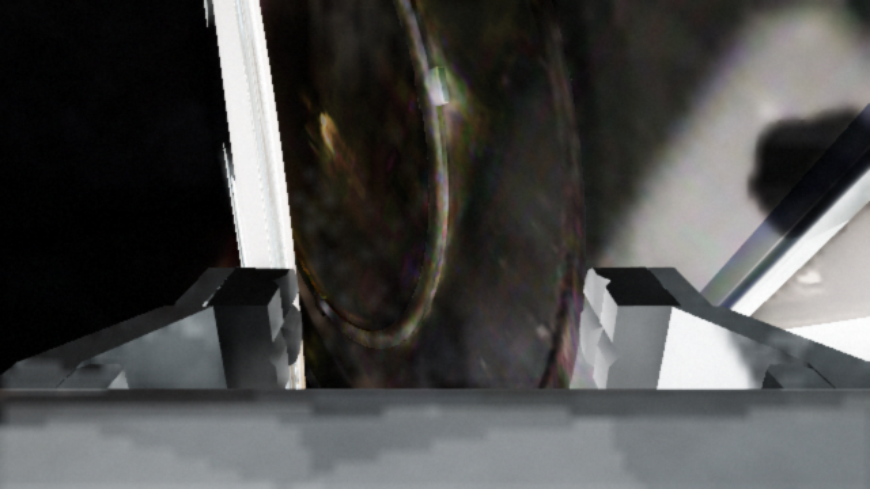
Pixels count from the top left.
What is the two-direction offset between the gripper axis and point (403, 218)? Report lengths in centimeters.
It's 1.7 centimeters left and 4.2 centimeters down in the gripper's frame.

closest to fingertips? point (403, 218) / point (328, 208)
Looks like point (403, 218).

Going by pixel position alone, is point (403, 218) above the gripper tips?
Yes.

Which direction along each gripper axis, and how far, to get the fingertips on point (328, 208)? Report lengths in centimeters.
In the end effector's own frame, reaching point (328, 208) takes a move of 7.1 centimeters left, 6.3 centimeters down and 24.4 centimeters forward.

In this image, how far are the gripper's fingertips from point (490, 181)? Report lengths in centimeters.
Looks like 11.1 centimeters.

